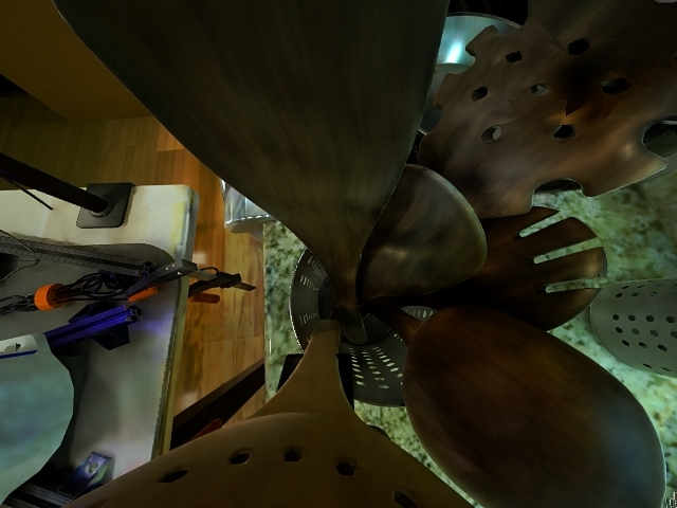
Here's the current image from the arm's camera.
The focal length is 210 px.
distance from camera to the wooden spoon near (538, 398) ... 64 mm
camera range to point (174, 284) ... 325 mm
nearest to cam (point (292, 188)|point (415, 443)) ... point (292, 188)
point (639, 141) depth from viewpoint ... 64 mm
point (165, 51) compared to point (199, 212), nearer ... point (165, 51)
